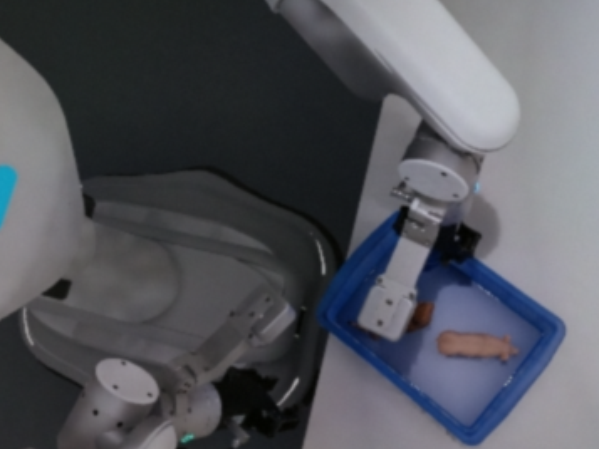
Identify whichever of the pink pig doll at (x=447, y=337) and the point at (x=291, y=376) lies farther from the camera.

point at (x=291, y=376)

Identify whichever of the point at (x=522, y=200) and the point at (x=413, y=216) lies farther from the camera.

point at (x=522, y=200)

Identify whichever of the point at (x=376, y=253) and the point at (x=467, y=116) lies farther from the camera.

point at (x=376, y=253)

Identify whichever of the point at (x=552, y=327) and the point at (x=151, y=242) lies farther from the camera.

point at (x=151, y=242)

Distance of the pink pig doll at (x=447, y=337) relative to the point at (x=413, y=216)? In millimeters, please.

298

